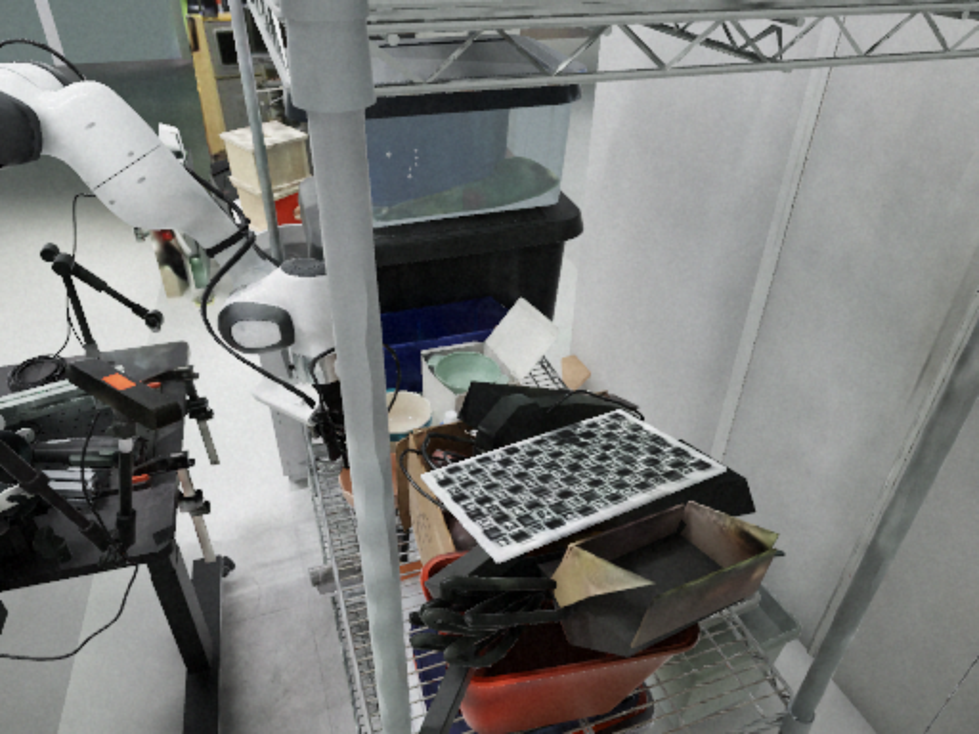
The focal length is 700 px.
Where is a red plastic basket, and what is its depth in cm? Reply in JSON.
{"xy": [547, 652], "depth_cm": 80.9}
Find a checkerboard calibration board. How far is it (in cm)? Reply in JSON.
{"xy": [528, 473], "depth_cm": 81.8}
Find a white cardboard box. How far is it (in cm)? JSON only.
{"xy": [513, 350], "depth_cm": 128.9}
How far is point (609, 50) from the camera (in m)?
2.104
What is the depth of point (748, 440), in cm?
184.7
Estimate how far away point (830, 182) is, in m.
1.435
